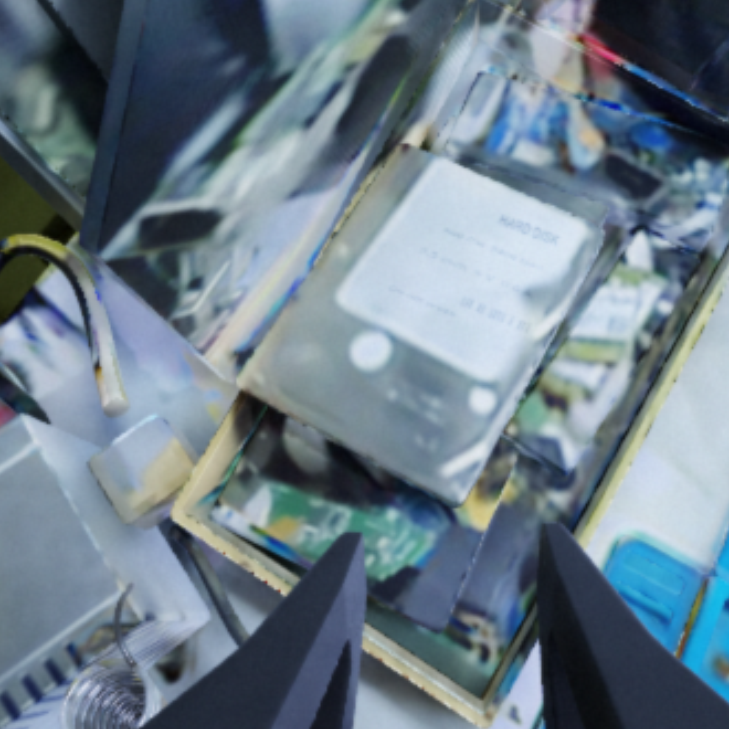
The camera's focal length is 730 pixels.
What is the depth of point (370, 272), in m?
0.20
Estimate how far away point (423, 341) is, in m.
0.20
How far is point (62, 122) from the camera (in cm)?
16.9
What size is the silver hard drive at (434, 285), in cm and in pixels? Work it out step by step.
True span ≈ 8.7 cm
Edge pixels: (346, 448), (492, 180)
Apparent span = √((492 − 346)² + (448 − 180)²) = 305 px
